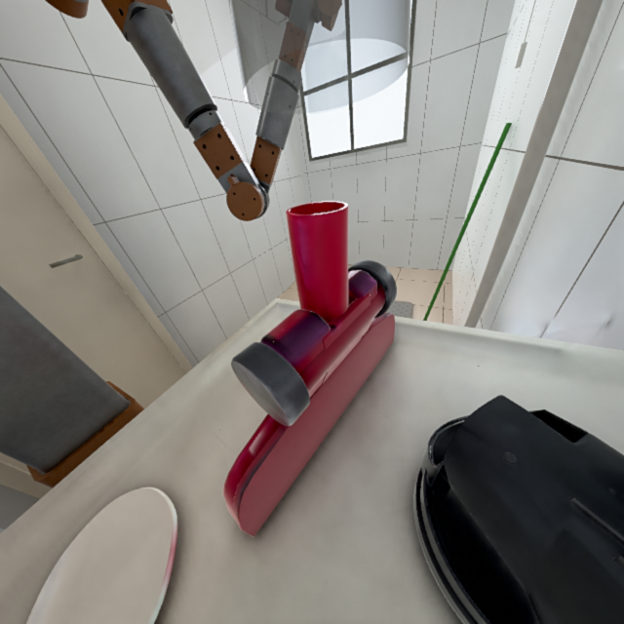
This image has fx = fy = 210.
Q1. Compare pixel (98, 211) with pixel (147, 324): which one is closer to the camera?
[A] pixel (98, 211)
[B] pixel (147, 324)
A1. A

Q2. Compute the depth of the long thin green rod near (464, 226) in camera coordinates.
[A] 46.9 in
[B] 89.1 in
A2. A

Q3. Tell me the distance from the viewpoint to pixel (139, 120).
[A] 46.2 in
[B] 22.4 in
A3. A

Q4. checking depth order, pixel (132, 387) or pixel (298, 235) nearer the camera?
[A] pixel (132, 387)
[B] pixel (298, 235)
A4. B

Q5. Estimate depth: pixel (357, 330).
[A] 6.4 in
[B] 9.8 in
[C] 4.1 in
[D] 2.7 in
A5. A

